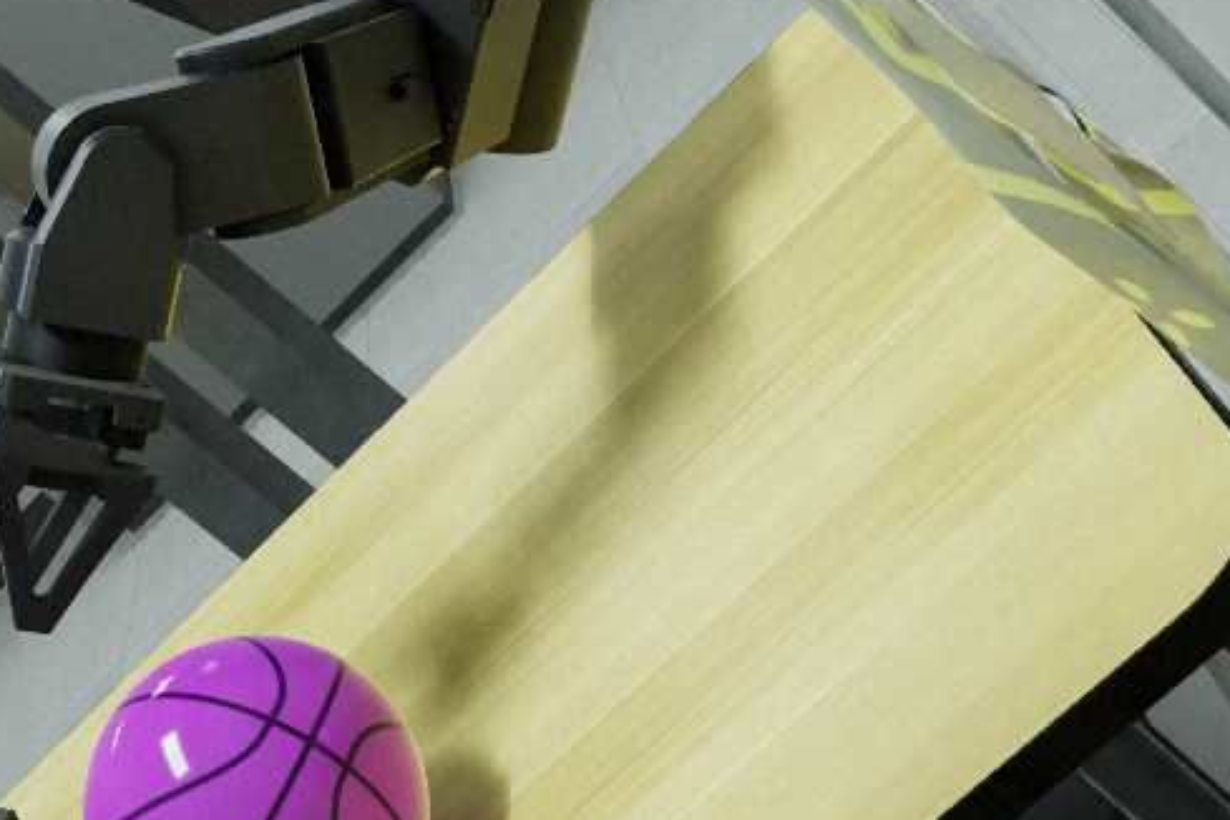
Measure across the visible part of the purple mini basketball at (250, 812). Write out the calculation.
Real size ≈ 12.8 cm
Opposite edges: (83, 812), (429, 812)
Apparent size = 429 − 83 = 346 px
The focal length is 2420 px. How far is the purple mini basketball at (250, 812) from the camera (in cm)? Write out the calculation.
Depth = focal length × real size / apparent size = 2420 × 12.8 / 346 = 89.5 cm
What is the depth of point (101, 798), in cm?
89.0
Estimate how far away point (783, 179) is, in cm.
110.9
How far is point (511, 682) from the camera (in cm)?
98.3
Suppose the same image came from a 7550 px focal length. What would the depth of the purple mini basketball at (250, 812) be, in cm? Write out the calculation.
Depth = focal length × real size / apparent size = 7550 × 12.8 / 346 = 279.3 cm
